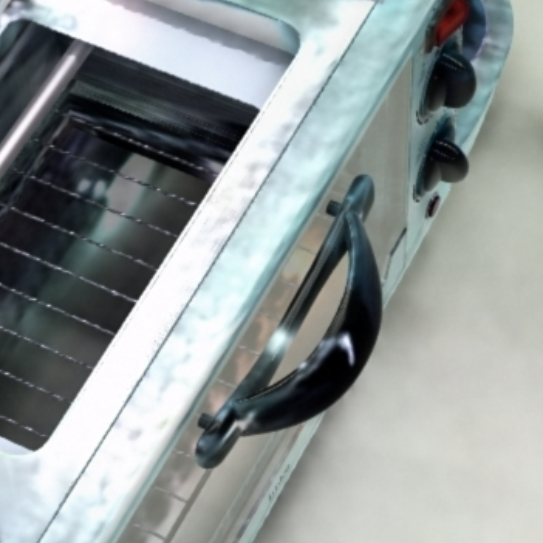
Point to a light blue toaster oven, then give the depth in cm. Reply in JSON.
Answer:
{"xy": [180, 303], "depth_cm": 73.4}

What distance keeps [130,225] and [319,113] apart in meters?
0.18

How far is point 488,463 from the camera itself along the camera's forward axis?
922mm

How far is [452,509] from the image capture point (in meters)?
0.91

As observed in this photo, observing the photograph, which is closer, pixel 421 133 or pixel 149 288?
pixel 149 288

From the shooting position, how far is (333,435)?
0.93m

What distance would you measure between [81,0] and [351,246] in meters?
0.17

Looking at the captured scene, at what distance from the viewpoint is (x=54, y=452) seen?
701 mm

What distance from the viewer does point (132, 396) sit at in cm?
71.3

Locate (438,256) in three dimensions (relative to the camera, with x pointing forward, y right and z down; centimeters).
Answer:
(98.2, 7.9, -0.7)

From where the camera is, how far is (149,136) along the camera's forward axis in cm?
94.2

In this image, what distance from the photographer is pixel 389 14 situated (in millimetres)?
801

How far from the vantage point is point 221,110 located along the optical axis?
88.8 centimetres

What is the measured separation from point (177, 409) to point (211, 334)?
3.2cm

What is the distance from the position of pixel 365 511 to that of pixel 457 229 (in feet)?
0.51

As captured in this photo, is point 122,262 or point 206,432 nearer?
point 206,432

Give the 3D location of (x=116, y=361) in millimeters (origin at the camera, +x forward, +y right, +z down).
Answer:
(721, -54, 31)

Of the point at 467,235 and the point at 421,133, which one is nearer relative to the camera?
the point at 421,133
